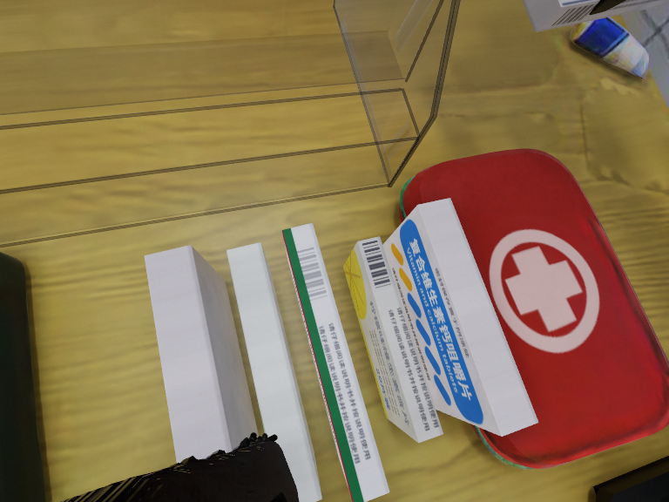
How far is the surface at (601,360) from me, looking through this camera? Answer in a sentence.
Answer: I'd estimate 0.200 meters.
So how far away from us is the surface at (554,462) in this picture? Tell me briefly.
Answer: 0.185 meters, roughly.
Is the surface at (666,385) or the surface at (316,281) the nearer one? Answer in a sentence.
Answer: The surface at (316,281) is nearer the lens.
